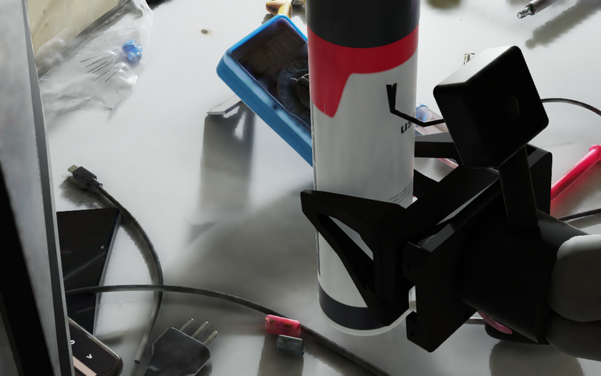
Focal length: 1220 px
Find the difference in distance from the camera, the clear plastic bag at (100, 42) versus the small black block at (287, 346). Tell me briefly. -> Looks like 21.2 centimetres.
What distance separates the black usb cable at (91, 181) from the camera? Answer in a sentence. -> The depth is 86.6 centimetres.
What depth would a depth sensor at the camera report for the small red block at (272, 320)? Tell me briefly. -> Close to 75.8 centimetres.
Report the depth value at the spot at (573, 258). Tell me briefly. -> Maybe 54.6 centimetres.
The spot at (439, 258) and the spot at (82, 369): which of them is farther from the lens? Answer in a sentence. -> The spot at (82, 369) is further away.
